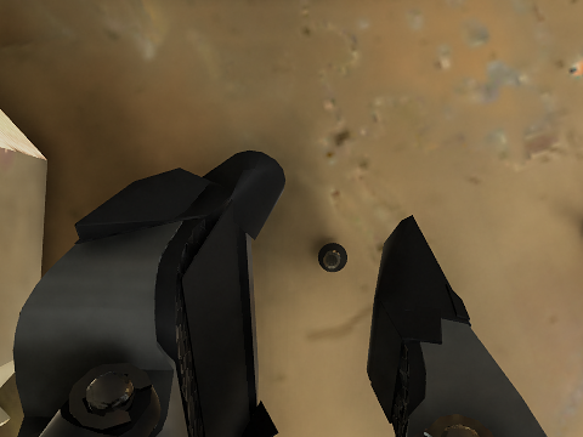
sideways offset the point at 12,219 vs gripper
6.5 centimeters to the left to line up with the point at 12,219.
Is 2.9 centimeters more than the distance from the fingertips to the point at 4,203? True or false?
false
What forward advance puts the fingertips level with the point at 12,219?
Roughly 0.7 centimeters.
